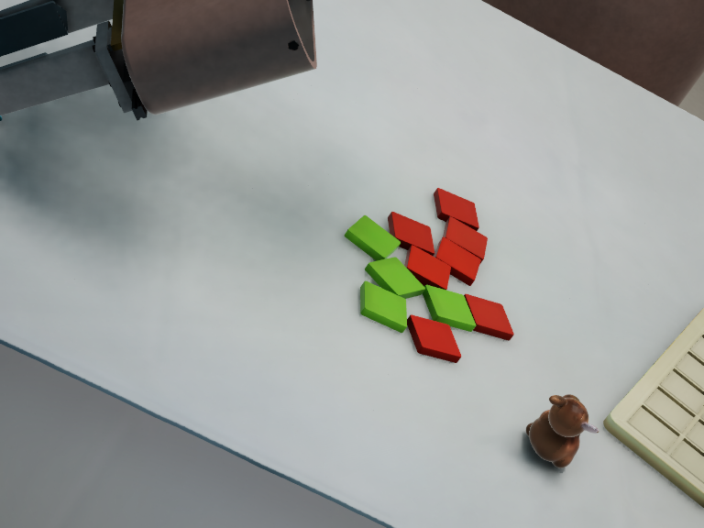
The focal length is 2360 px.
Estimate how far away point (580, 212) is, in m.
1.45
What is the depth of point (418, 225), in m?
1.32
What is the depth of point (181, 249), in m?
1.19
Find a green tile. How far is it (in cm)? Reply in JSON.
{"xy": [451, 304], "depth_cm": 127.6}
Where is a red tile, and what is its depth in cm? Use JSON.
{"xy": [470, 237], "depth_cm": 134.4}
